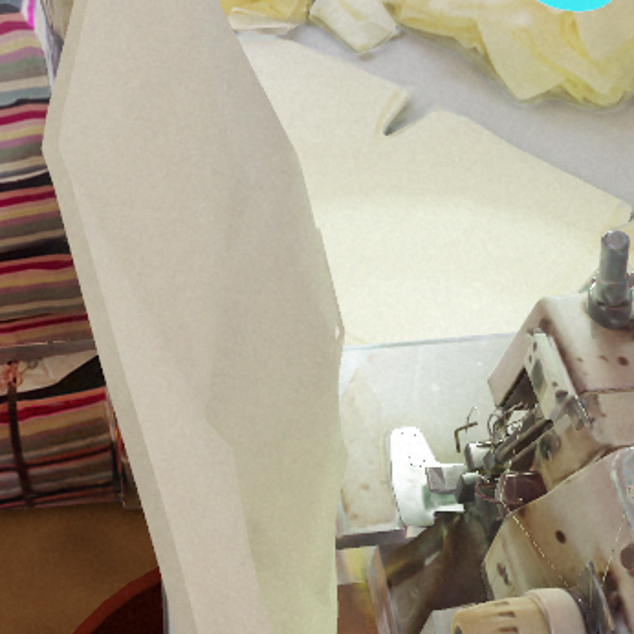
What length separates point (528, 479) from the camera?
0.355 m

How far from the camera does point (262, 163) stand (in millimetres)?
238

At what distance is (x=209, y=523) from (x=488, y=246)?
0.540 metres

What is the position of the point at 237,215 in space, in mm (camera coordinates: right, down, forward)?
(-18, -23, 204)

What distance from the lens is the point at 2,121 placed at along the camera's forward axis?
87.2 cm

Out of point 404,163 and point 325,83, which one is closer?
point 404,163

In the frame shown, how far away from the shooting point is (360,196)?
666 millimetres

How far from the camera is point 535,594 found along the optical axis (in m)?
0.307

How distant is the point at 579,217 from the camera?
2.182 feet

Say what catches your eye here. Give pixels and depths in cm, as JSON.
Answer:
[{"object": "large fabric panel", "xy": [217, 288], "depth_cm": 18.9}]

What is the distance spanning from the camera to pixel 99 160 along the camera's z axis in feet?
0.387

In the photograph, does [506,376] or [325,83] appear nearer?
[506,376]

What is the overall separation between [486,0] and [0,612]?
0.924 m

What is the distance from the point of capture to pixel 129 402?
0.089m

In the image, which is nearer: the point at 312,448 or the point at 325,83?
the point at 312,448

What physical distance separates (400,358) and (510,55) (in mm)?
389

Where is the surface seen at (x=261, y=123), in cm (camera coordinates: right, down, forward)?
(-1.5, -5.3, 25.1)

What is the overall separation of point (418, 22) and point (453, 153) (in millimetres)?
166
